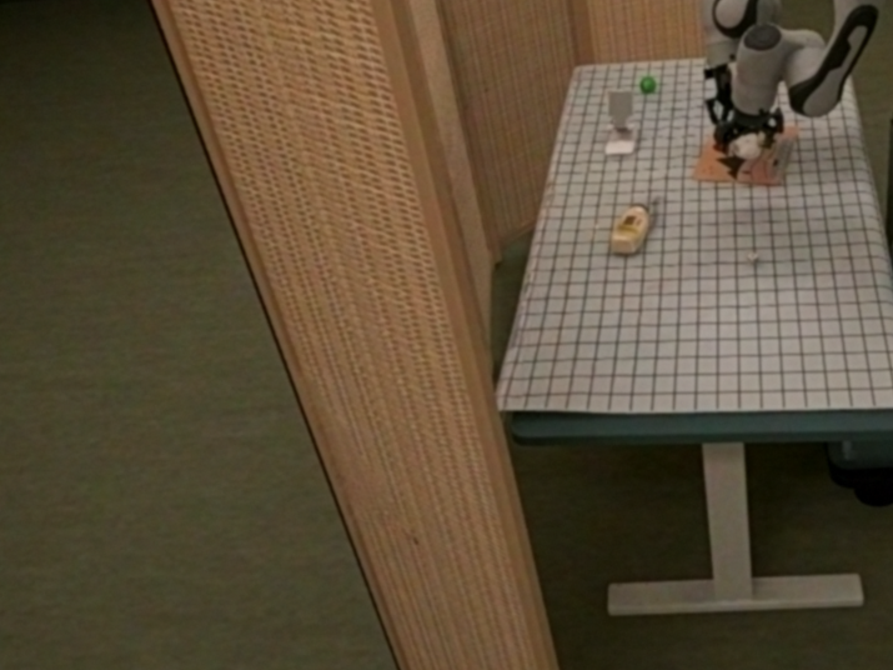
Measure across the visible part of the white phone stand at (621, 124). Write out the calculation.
True size ≈ 15.6 cm
Edges: (620, 154), (623, 90)
Size in pixels = √((623 − 620)² + (154 − 90)²) = 64 px
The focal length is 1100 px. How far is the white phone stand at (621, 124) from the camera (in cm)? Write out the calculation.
Distance from the camera = focal length × true size ÷ size in pixels = 1100 × 15.6 ÷ 64 = 268.1 cm
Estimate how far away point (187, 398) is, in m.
3.220
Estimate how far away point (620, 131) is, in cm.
270.7
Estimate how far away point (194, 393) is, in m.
3.235
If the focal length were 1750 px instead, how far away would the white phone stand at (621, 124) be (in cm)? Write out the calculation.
Distance from the camera = focal length × true size ÷ size in pixels = 1750 × 15.6 ÷ 64 = 426.6 cm
